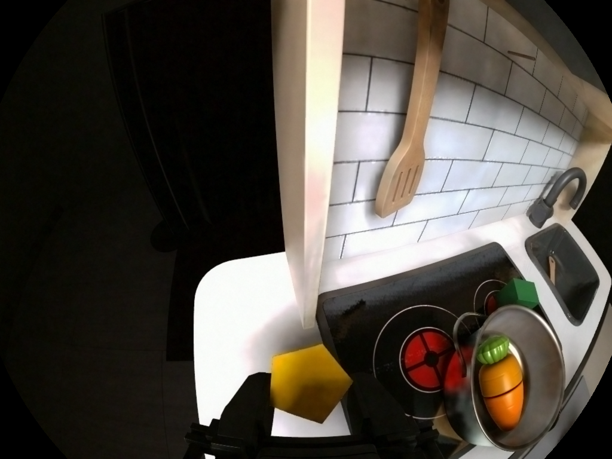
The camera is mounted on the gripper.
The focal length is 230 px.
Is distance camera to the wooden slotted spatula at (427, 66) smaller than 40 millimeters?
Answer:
No.
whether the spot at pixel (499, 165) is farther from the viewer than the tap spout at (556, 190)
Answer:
No.
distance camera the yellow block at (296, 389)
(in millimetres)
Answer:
85
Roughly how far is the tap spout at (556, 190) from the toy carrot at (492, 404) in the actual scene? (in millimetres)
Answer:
377
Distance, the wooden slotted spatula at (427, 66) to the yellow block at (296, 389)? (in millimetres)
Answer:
166
